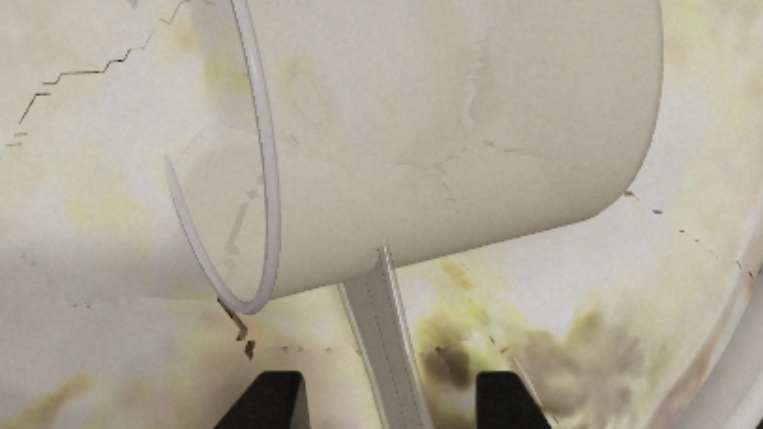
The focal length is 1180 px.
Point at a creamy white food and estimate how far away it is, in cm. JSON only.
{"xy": [94, 220], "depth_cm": 13.4}
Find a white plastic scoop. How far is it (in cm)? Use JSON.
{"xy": [542, 103], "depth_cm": 11.3}
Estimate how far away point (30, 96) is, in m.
0.130
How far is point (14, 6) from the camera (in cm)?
12.8
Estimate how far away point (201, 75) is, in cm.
14.1
